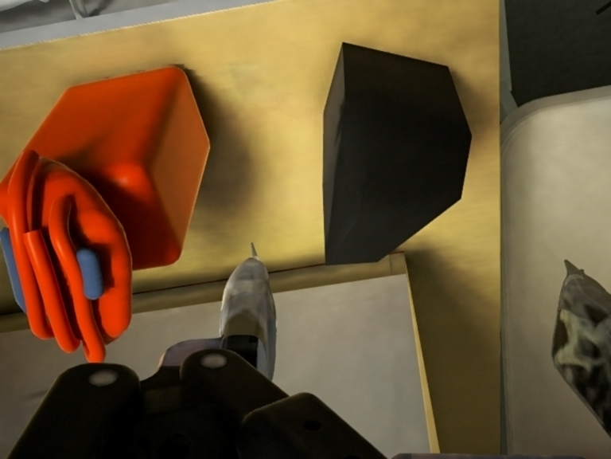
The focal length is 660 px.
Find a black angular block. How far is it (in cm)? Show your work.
Location: (402, 127)
Endpoints: (323, 154), (468, 155)
Size in the image = √((468 − 323)² + (155 − 154)²) = 145 px
Real size ≈ 6.9 cm
Distance = focal length × real size / size in the image = 660 × 6.9 / 145 = 31.4 cm
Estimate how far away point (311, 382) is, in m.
0.330
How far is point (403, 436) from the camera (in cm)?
29.4
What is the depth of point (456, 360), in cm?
49.3
